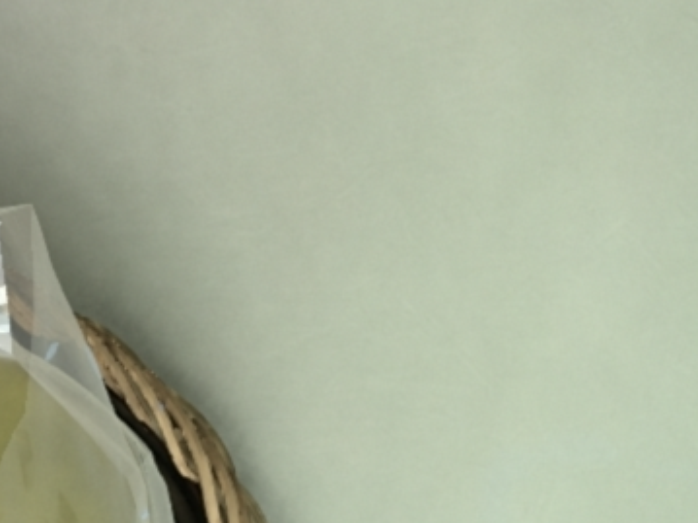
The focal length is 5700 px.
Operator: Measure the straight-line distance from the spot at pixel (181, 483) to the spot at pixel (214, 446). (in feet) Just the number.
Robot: 0.3
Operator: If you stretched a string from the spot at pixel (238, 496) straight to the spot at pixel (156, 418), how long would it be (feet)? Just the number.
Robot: 0.1
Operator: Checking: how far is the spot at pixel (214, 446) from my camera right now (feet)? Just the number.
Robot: 4.7
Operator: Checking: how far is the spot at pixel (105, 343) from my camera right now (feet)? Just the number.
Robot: 4.7
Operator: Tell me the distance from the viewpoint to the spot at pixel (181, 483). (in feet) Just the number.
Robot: 5.0
